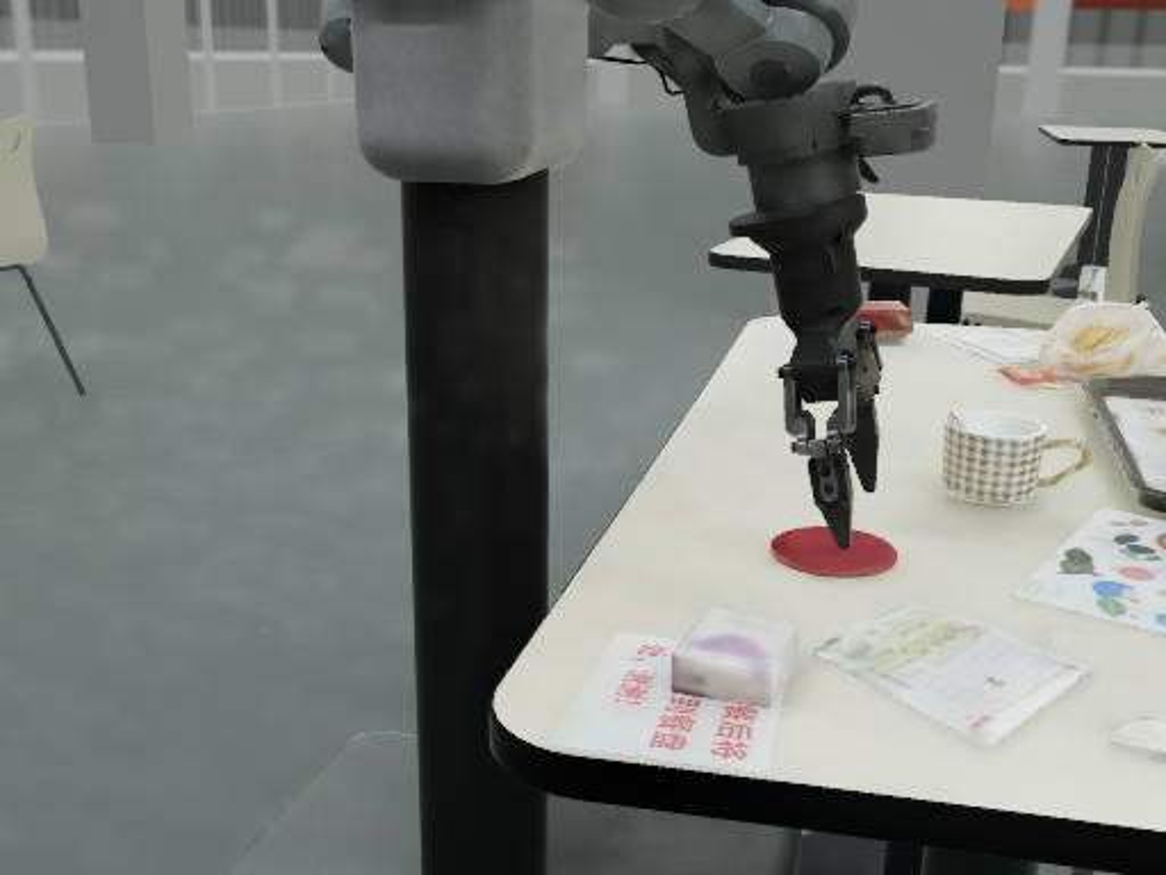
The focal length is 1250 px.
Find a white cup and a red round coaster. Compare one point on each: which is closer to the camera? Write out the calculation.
White cup: pixel (994, 475), depth: about 97.6 cm
Red round coaster: pixel (864, 559), depth: about 87.2 cm
Comparison: 87.2 < 97.6
Closer to the camera: red round coaster
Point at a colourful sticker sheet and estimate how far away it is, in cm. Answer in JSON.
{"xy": [1103, 582], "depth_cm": 84.4}
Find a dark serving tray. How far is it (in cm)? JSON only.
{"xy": [1158, 390], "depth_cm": 131.4}
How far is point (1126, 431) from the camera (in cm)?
118.5
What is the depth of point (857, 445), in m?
0.800
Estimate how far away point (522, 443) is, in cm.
110.5
